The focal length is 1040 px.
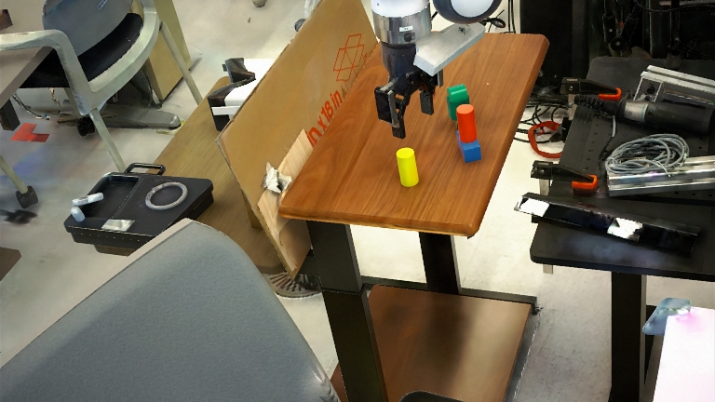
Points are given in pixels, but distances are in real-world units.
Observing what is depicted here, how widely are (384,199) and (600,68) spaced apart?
1.883 feet

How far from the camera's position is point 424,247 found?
2457 millimetres

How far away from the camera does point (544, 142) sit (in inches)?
118.58

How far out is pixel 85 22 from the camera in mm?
2798

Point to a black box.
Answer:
[132, 210]

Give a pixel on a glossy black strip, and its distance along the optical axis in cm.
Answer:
(624, 221), 162.0 cm

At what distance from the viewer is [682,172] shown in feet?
5.378

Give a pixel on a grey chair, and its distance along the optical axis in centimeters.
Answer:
[89, 42], 279.8 centimeters

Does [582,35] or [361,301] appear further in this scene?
[582,35]

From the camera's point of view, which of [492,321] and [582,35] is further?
[582,35]

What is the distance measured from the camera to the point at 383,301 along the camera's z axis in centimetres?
254.3

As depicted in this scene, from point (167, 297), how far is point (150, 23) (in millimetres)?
2027

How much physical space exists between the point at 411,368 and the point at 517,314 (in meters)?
0.290

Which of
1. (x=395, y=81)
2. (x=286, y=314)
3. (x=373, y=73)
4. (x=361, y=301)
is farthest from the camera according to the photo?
(x=373, y=73)

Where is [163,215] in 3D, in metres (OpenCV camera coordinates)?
(-0.364, 0.027, 1.945)

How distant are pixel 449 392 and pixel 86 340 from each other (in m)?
1.310

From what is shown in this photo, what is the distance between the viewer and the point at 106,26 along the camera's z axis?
9.350 feet

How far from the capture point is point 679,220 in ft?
5.343

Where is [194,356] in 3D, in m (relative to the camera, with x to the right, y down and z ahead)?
(-0.190, 0.181, 1.204)

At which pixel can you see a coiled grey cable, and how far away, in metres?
(630,169), 1.647 metres

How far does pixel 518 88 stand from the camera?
192.0cm
